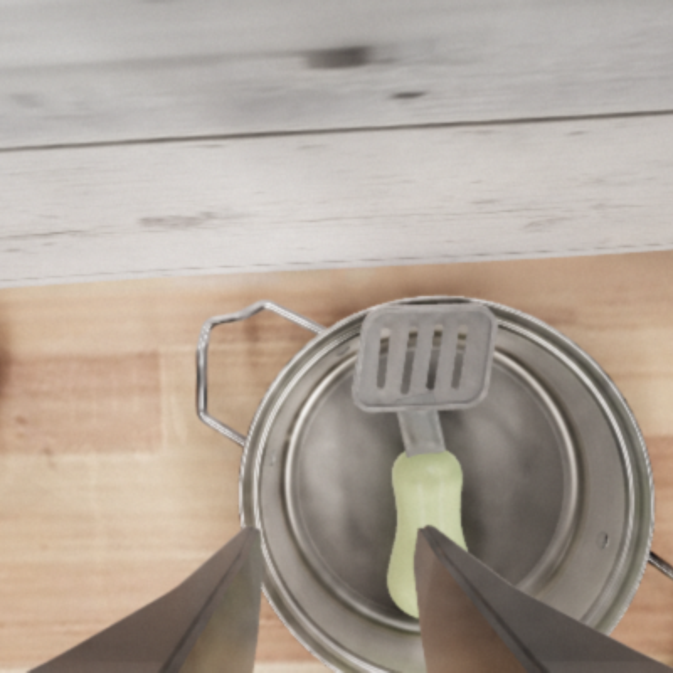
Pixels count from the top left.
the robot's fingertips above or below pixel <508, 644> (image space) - Above.
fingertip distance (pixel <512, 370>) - 9.0 centimeters.
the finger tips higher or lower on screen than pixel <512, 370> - Lower.
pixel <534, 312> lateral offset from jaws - Right: 5.6 centimeters.
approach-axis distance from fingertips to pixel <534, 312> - 8.4 centimeters.
